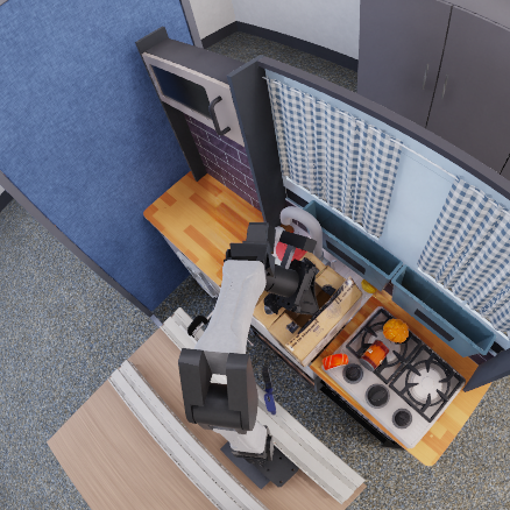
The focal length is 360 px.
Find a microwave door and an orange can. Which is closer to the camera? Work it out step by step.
Microwave door: at (215, 96), depth ≈ 64.3 cm
Orange can: at (375, 353), depth ≈ 79.7 cm
Depths: 64.3 < 79.7
Closer to the camera: microwave door
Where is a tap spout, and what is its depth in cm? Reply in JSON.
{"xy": [310, 224], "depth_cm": 78.9}
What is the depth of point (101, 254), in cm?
112.3
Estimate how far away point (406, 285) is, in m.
0.819
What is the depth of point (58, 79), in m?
0.655
